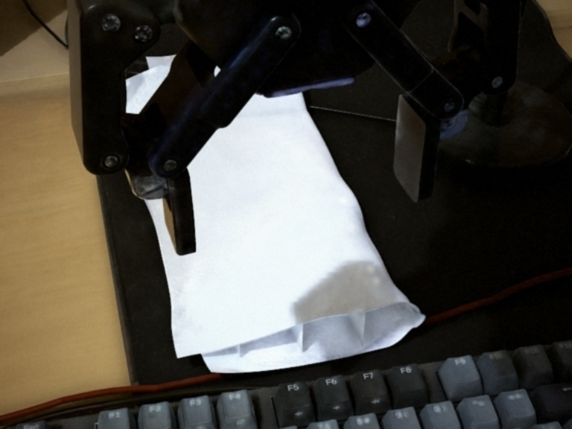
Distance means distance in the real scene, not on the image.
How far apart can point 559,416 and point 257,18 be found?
0.878 ft

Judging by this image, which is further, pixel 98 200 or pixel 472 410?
pixel 98 200

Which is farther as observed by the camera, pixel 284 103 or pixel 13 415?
pixel 284 103

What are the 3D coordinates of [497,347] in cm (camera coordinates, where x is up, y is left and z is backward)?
(-7.5, -12.0, -50.8)

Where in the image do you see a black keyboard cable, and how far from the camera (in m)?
(118,404), 0.466 m

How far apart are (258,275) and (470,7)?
253 millimetres

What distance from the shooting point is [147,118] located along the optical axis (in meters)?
0.297

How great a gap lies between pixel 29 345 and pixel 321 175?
0.711 feet

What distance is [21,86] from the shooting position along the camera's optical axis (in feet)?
2.266

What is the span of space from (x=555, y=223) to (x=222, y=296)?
233 millimetres

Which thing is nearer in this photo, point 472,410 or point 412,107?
point 412,107

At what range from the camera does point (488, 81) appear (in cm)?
31.3

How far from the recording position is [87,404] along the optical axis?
1.529ft

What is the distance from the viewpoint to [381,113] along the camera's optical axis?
2.266ft

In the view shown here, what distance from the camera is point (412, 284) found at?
1.790ft

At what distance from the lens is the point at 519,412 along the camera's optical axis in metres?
0.431

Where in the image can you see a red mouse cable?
(40,408)

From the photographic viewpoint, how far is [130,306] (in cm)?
52.7

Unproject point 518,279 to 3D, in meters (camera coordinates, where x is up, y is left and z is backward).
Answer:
(-0.040, -0.142, -0.552)
